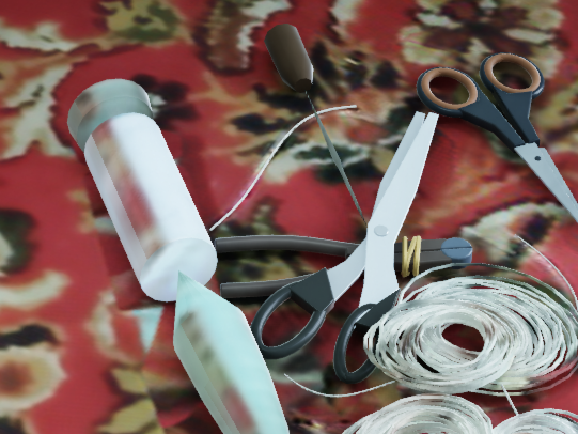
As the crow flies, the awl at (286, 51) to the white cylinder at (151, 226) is 0.144 meters.
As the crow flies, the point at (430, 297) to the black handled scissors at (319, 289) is 0.043 meters.
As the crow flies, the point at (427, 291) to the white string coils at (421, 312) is 0.029 meters.
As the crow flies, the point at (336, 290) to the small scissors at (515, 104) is 0.144 meters.
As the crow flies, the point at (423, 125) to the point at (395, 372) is 0.143 meters.
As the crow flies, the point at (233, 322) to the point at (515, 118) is 0.190 meters.
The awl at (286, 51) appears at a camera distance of 0.957 meters.
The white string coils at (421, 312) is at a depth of 0.825 meters.
